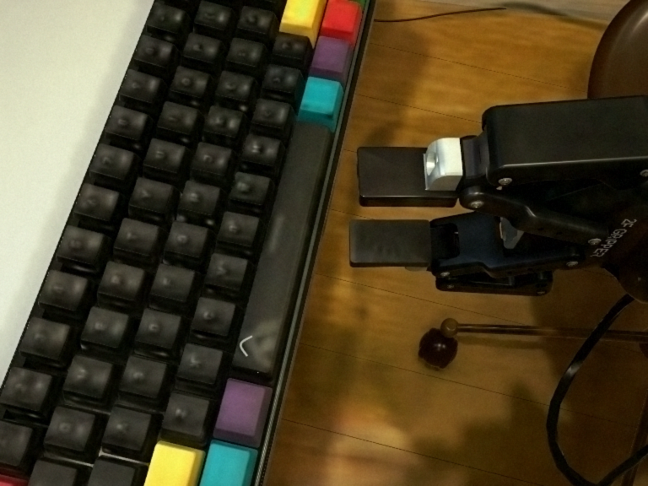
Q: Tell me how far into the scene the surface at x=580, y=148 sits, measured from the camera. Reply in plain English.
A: The surface at x=580, y=148 is at a depth of 24.4 cm.
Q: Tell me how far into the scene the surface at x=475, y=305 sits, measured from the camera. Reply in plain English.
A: The surface at x=475, y=305 is at a depth of 109.7 cm.
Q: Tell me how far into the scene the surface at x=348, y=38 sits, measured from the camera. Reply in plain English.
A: The surface at x=348, y=38 is at a depth of 34.1 cm.
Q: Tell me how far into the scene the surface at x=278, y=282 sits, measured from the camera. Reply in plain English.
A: The surface at x=278, y=282 is at a depth of 28.7 cm.
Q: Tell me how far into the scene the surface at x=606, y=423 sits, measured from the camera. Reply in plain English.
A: The surface at x=606, y=423 is at a depth of 103.6 cm.
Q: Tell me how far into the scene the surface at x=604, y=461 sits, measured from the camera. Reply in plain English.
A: The surface at x=604, y=461 is at a depth of 101.5 cm.
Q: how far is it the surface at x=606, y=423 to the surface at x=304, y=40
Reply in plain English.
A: The direct distance between the surface at x=606, y=423 and the surface at x=304, y=40 works out to 89.2 cm.
